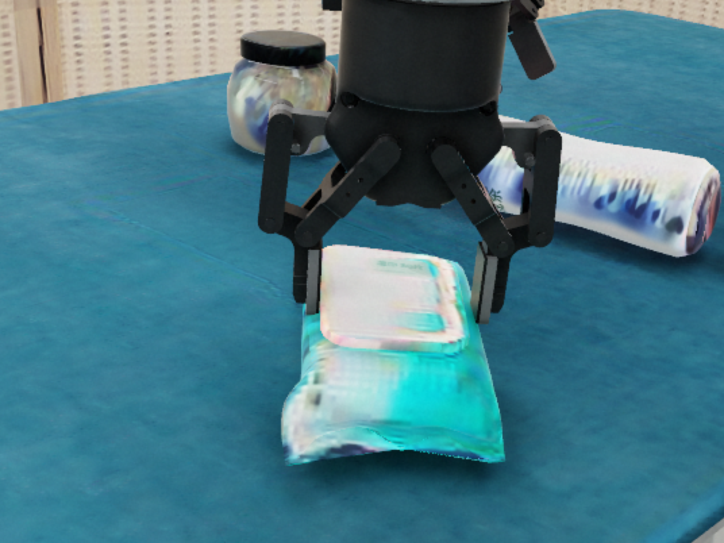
[request] What is the true 3D distance from the white bottle at pixel (x=649, y=218) to the teal wet wipes pack at pixel (x=418, y=382)?
[reply] I'd say 28.0cm.
[request] How far back from the lens is the point at (x=376, y=331)?
[reply] 51.5cm, roughly.
[request] Of the white bottle at pixel (x=649, y=218) and the point at (x=349, y=89), which lies nearer to the camera?
[reply] The point at (x=349, y=89), I think.
[request] Depth estimate for the teal wet wipes pack at pixel (x=418, y=382), please.
[reply] I'd estimate 49.6cm.
